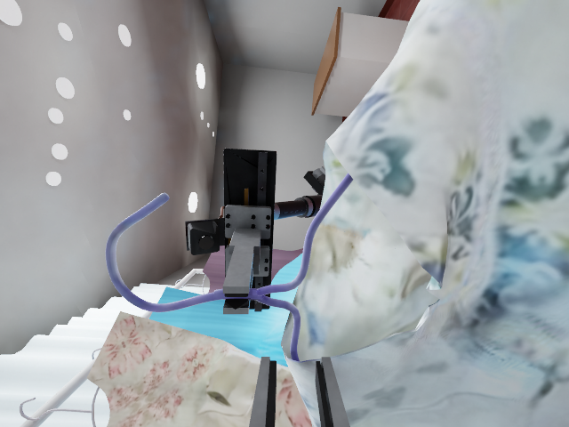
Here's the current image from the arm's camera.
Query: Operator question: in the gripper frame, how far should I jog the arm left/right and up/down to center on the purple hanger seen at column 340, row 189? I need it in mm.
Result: Right: 22 mm; up: 82 mm.
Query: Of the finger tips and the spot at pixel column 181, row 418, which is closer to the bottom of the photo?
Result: The spot at pixel column 181, row 418.
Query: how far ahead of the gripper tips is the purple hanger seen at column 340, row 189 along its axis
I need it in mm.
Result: Roughly 24 mm.
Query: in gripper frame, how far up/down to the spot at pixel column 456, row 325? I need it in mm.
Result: Up: 20 mm.
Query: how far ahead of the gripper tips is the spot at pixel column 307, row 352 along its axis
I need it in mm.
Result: Roughly 36 mm.
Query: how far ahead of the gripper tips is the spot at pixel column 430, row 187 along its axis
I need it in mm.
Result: Roughly 6 mm.
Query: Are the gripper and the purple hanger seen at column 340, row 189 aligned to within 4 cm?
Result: No.
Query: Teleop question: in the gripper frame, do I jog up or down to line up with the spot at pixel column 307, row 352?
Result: Down.
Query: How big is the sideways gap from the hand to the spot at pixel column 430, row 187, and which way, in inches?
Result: Right: 2.1 in.
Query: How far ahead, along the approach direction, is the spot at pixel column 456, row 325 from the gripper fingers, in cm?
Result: Roughly 0.6 cm.
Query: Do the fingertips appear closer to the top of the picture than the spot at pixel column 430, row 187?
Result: No.
